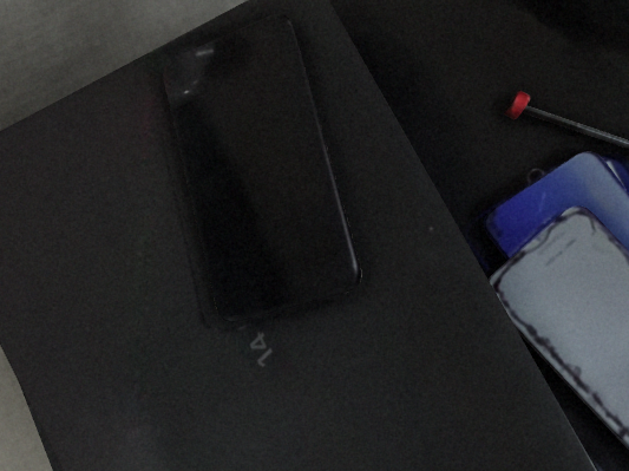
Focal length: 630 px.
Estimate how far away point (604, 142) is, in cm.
37.1
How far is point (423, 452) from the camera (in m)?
0.311
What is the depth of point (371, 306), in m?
0.324
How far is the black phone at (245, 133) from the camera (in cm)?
33.9
